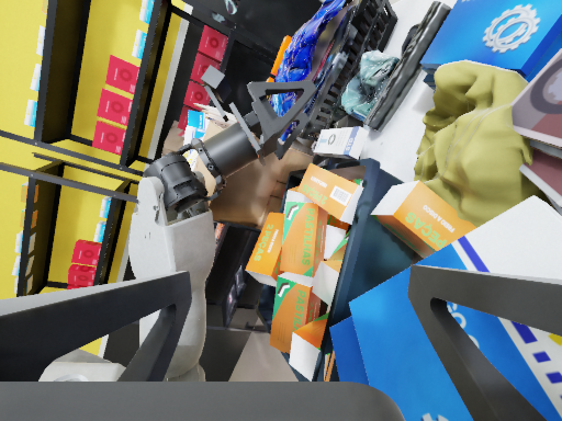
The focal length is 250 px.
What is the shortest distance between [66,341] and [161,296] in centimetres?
3.2

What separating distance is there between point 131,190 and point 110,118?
0.543 m

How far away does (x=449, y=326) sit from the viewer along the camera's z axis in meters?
0.080

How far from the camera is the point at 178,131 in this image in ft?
4.752

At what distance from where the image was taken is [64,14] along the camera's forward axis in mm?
1132

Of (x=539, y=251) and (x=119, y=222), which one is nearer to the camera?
(x=539, y=251)

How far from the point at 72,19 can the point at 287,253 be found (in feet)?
5.453

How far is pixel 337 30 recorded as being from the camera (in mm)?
497

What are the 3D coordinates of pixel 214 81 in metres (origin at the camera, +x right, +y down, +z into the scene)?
(-0.087, -0.170, 0.325)

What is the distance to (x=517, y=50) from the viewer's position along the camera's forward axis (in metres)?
0.217

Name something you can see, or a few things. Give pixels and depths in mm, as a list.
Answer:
- orange white box [304,361]: 292 mm
- black plastic basket [390,26]: 503 mm
- small white box [347,145]: 426 mm

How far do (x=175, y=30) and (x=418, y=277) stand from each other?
1813 mm

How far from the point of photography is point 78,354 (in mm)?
409

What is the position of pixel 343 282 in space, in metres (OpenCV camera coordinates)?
(0.068, 0.079, 0.272)

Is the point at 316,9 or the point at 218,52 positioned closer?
the point at 218,52

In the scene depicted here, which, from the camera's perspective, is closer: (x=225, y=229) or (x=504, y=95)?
(x=504, y=95)

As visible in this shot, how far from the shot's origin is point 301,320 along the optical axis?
32.6 cm

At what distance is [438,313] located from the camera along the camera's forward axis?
8.4 cm
